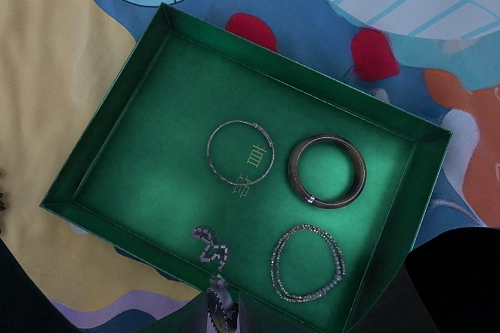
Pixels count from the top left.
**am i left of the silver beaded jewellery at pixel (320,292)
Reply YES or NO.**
YES

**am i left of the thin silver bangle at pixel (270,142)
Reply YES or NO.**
YES

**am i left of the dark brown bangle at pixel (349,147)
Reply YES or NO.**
YES

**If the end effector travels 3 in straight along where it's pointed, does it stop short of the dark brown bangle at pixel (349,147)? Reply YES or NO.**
YES

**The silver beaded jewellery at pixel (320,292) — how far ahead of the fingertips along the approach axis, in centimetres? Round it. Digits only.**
6

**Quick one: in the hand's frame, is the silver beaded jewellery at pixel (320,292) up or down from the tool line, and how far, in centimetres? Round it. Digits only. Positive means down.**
7

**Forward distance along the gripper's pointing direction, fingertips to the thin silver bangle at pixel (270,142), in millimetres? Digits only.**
120

